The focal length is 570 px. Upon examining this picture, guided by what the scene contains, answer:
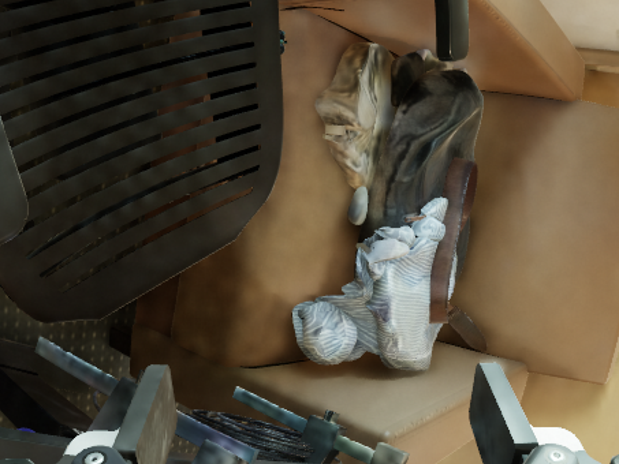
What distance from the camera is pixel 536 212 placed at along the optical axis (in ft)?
3.572

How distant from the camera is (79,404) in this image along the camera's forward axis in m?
1.088

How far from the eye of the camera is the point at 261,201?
2.420 feet

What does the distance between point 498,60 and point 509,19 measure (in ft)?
0.548

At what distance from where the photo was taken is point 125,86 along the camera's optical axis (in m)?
0.588

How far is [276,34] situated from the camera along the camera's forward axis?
2.279ft

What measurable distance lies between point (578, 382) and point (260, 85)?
3.303 ft

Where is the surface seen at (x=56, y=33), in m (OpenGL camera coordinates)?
(-0.251, 0.205, -0.518)

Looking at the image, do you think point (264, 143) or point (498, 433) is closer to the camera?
point (498, 433)

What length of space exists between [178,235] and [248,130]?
0.164 meters

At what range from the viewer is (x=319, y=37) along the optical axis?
849 millimetres

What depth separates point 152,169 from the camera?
2.023 feet

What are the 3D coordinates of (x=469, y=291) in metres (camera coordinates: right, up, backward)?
(0.334, -0.121, -1.164)

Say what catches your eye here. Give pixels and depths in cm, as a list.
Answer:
- belt (459, 199): 89.8 cm

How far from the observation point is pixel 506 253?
111.6 cm

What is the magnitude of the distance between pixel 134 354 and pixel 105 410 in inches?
26.57

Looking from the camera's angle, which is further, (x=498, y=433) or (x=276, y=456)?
(x=276, y=456)
